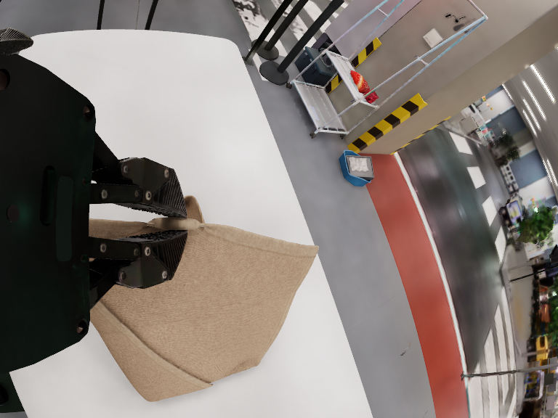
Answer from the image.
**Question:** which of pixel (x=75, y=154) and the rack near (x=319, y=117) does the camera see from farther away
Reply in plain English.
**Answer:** My answer is the rack near (x=319, y=117).

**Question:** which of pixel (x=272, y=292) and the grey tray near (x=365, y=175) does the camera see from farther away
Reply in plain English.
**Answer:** My answer is the grey tray near (x=365, y=175).

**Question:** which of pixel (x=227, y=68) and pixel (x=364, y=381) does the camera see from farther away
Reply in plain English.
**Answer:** My answer is pixel (x=364, y=381).

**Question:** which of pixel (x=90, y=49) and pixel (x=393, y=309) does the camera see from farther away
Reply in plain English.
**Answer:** My answer is pixel (x=393, y=309).

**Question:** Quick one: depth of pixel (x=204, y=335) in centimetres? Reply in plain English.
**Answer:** 27.5 centimetres, roughly.

